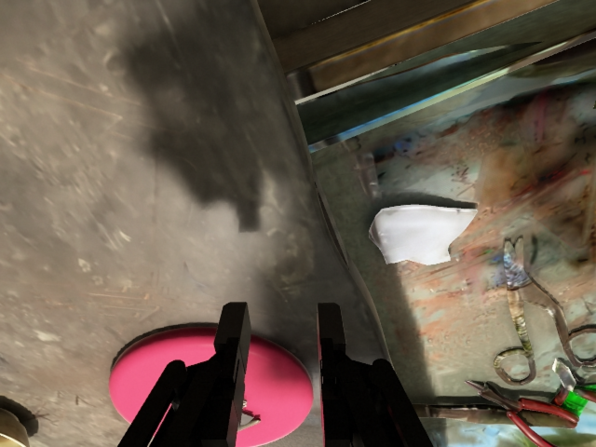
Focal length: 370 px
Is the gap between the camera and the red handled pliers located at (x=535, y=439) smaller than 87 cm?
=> Yes.
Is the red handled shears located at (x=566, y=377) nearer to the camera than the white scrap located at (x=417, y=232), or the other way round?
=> The white scrap.
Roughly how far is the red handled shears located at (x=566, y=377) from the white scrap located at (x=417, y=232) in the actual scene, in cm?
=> 26.6 cm.
